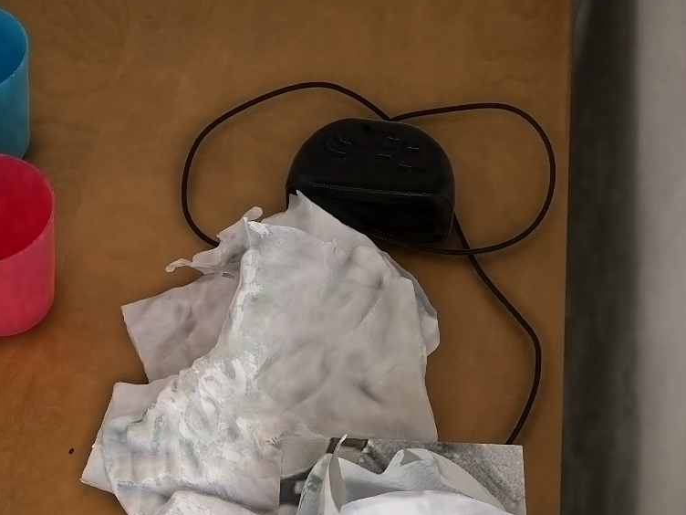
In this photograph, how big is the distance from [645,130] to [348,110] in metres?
0.189

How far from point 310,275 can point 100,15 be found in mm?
309

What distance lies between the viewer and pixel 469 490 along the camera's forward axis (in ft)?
1.983

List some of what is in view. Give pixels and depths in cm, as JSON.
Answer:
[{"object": "black cable", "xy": [353, 95], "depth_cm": 94.2}, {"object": "white crumpled tissues", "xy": [292, 342], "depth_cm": 78.8}]

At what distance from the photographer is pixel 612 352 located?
38.35 inches

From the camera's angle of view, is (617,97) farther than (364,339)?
Yes

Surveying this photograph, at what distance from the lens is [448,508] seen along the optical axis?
582 millimetres

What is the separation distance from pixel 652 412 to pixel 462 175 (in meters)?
0.209

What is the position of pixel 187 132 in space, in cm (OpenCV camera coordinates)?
(-9.8, -7.8, 94.5)

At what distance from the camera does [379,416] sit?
0.792 m

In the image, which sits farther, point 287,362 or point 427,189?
point 427,189

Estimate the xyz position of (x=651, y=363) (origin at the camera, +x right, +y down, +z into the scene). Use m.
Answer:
(0.170, 0.059, 0.825)

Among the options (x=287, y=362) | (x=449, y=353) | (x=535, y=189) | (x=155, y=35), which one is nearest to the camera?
(x=287, y=362)

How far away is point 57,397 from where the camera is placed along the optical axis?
82.9cm

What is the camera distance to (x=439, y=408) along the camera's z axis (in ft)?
2.738

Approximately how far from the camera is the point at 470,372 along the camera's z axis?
84.9 centimetres

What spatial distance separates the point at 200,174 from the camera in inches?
36.45

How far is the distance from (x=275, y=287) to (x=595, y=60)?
555 millimetres
